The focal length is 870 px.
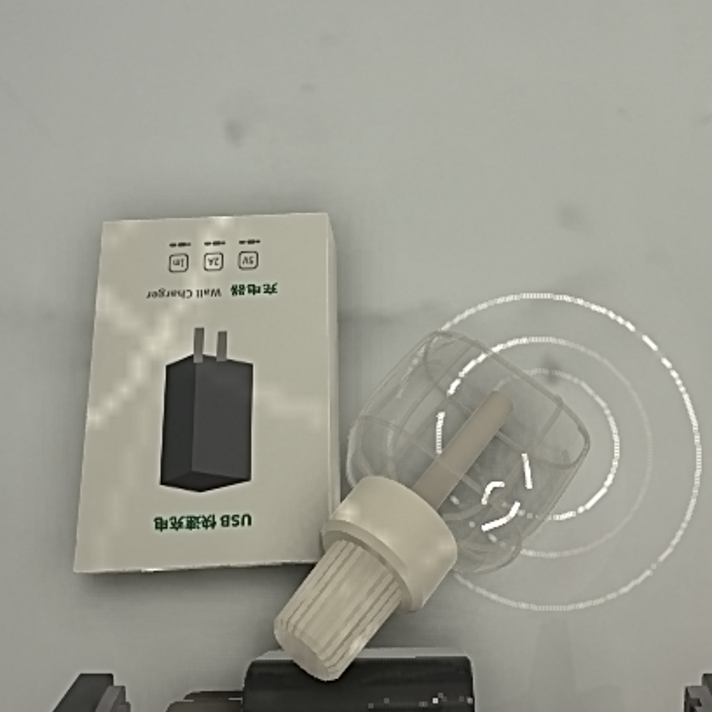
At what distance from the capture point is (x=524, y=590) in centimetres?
20.4

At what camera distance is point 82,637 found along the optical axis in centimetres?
20.8

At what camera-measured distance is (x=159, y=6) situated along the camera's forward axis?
0.810ft

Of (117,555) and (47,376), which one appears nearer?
(117,555)

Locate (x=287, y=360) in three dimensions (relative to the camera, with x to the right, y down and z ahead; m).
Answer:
(-0.015, 0.000, 0.195)

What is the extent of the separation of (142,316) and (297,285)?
3.5 cm

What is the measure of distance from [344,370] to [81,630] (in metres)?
0.08

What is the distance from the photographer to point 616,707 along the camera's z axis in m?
0.20

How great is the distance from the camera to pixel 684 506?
205 millimetres

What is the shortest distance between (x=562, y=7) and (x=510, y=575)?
157 mm

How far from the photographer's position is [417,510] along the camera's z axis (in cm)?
17.0

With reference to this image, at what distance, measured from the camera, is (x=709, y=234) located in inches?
8.66

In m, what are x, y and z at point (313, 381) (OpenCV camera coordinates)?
(-0.009, 0.005, 0.193)

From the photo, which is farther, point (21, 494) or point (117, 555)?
point (21, 494)

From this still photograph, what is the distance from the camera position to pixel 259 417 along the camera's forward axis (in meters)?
0.19

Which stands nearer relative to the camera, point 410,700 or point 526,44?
point 410,700

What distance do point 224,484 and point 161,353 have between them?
0.107ft

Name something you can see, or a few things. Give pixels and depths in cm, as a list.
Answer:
- clear repellent liquid bottle (428, 421): 18.0 cm
- white charger packaging box (161, 458): 19.2 cm
- black charger (417, 702): 16.6 cm
